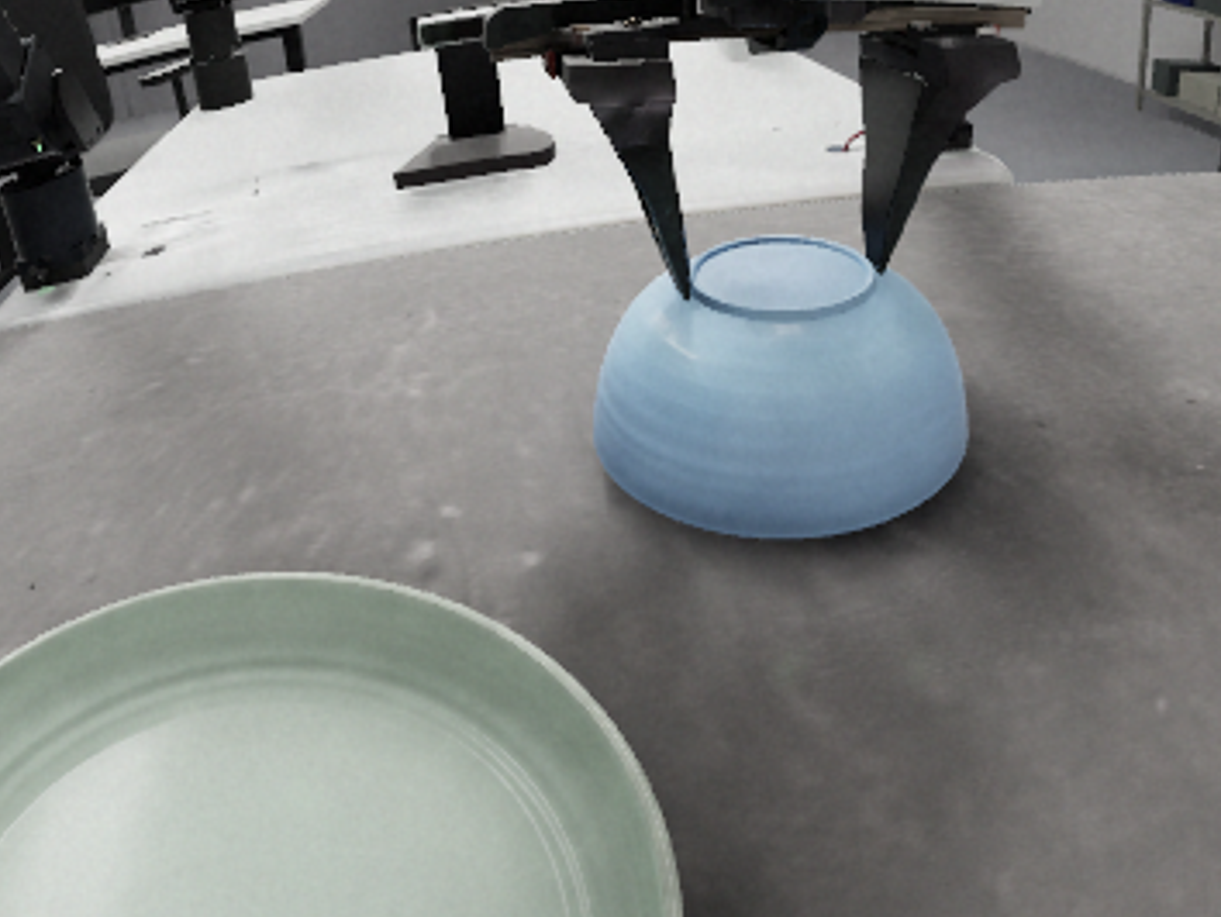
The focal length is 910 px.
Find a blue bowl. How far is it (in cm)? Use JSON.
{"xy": [850, 360], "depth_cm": 26.0}
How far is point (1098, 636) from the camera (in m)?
0.219
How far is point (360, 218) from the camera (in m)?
0.549
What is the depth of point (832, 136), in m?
0.633
